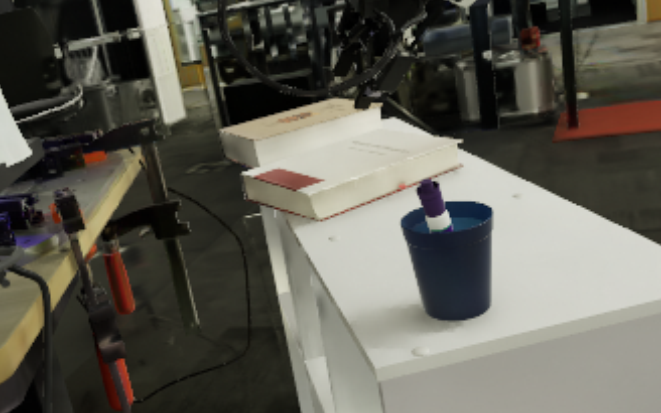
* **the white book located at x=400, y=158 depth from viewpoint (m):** 0.998
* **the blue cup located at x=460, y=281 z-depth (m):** 0.613
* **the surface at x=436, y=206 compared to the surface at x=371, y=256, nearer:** surface at x=436, y=206
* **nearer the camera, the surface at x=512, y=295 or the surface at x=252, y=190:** surface at x=512, y=295
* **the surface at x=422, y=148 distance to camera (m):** 1.028
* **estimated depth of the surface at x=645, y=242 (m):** 0.724
